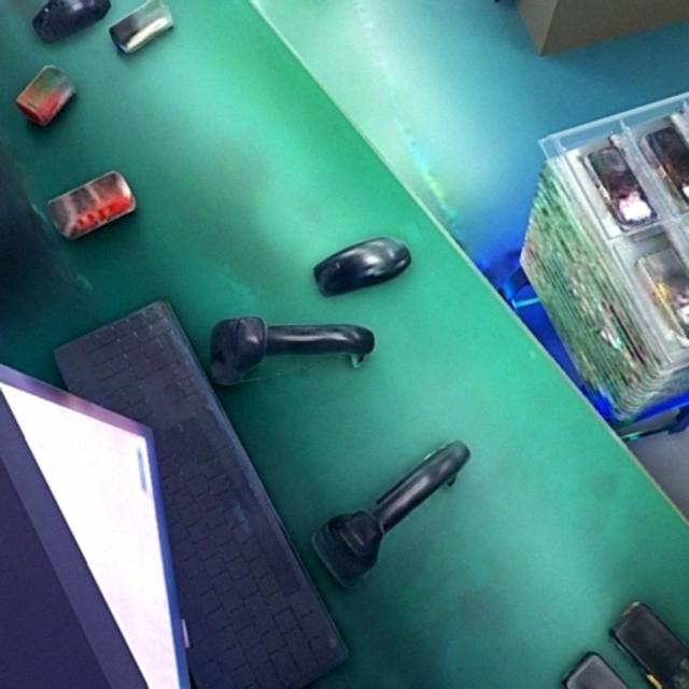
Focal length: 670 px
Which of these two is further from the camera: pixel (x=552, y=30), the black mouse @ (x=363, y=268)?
Pixel (x=552, y=30).
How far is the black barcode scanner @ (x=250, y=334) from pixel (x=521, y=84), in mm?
1405mm.
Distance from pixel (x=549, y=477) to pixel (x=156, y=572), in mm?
400mm.
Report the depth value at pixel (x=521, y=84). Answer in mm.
1771mm.
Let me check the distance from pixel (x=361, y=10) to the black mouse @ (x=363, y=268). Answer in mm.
1412mm.
